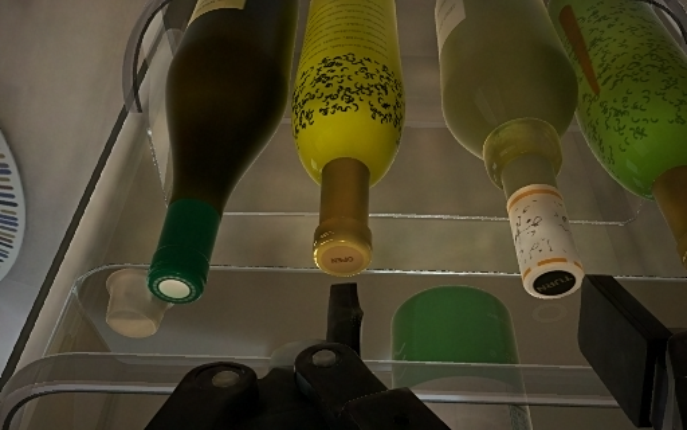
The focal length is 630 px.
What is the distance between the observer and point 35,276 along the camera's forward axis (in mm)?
1852

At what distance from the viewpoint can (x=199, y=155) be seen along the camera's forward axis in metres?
0.34

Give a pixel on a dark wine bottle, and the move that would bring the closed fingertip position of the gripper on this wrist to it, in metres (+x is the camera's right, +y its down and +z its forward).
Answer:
(208, 137), offset (-0.107, -0.068, 0.172)

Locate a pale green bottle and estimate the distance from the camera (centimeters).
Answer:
(505, 92), 36.0 centimeters

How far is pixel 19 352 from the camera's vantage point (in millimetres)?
370

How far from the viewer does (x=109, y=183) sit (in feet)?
1.36

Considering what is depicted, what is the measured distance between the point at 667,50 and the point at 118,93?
120.5 cm

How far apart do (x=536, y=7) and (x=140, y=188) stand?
0.30 m

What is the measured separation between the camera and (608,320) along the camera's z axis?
0.480ft

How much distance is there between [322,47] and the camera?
38.4cm

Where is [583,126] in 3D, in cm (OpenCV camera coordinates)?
(15.1, -5.5, 39.4)

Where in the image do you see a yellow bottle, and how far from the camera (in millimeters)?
(356, 143), 339 millimeters

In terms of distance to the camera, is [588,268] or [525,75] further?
[588,268]

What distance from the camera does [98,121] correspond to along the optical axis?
1.41 metres

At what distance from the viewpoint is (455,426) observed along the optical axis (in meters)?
0.27

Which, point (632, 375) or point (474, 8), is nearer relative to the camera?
point (632, 375)

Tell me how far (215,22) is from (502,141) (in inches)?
7.56

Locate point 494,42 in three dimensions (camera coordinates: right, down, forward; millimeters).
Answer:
(90, -103, 375)

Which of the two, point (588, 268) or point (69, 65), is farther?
point (69, 65)

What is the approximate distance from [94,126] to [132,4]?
344 mm
